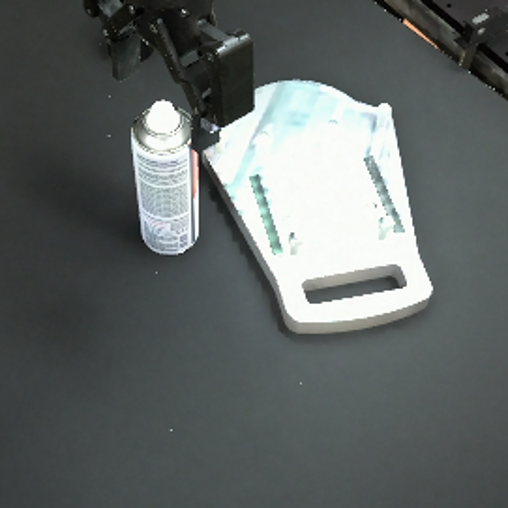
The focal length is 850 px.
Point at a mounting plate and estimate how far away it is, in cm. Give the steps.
Position in the image: (270, 173)
Edge pixels: (238, 224), (404, 186)
Span in the image = sqrt((404 - 238)^2 + (224 - 186)^2) = 170 px
Real span: about 15.9 cm
Distance from the camera = focal length * real span / span in the image = 850 * 15.9 / 170 = 79.5 cm
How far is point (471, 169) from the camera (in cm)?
82.3
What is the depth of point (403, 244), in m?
0.75
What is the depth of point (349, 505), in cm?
64.1
